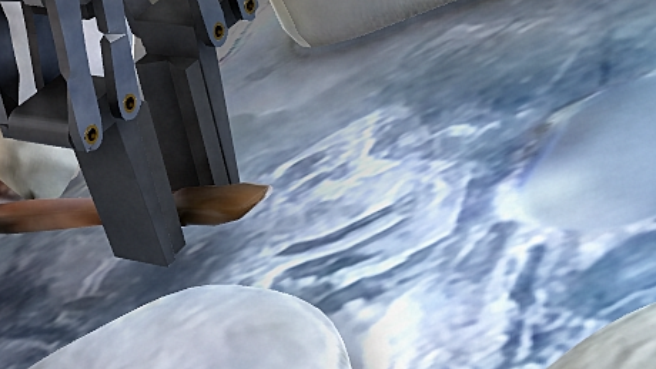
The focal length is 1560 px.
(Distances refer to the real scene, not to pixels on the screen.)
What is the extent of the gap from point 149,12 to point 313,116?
11.6 centimetres

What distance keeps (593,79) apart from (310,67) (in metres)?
0.162

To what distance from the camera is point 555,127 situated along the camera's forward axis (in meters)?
0.530

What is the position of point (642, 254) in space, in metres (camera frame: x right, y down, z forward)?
(0.088, 0.019, 0.431)

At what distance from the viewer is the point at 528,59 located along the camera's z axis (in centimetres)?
59.3

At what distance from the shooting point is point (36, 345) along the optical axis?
1.739 feet

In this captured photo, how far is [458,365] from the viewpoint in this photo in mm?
415

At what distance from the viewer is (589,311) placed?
0.414 metres

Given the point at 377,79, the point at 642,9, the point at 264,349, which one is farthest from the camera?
the point at 377,79

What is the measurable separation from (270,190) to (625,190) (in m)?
0.121

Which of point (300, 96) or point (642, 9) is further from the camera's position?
point (300, 96)

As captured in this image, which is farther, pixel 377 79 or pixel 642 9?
pixel 377 79

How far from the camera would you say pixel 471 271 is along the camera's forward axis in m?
0.461

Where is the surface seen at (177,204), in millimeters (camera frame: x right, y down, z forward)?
(-50, 7, 527)

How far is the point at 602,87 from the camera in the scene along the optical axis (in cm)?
54.4

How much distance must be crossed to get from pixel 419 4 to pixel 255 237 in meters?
0.171

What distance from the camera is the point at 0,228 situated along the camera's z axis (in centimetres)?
57.9
